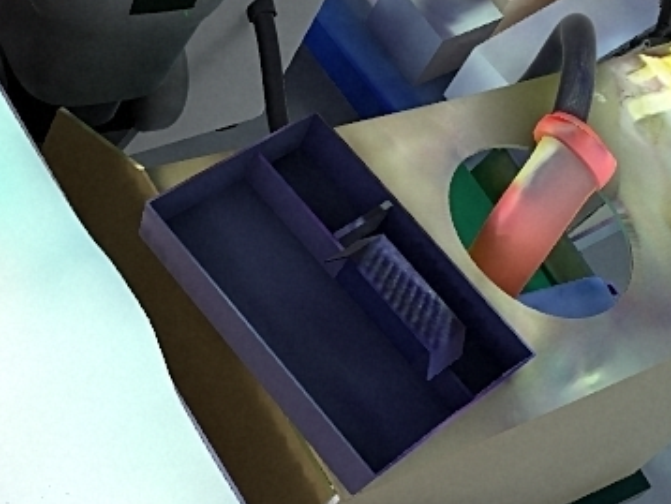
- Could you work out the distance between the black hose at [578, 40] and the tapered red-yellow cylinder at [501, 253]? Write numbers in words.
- twenty-two centimetres
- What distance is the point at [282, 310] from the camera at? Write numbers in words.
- one hundred forty-seven centimetres
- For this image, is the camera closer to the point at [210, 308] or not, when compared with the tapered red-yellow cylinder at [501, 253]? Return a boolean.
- true
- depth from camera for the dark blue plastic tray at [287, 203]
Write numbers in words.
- one hundred fifty centimetres
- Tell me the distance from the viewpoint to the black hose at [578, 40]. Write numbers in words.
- one hundred seventy-three centimetres
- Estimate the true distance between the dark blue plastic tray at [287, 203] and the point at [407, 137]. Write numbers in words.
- seventeen centimetres
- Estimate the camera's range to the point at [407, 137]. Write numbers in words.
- one hundred sixty-three centimetres
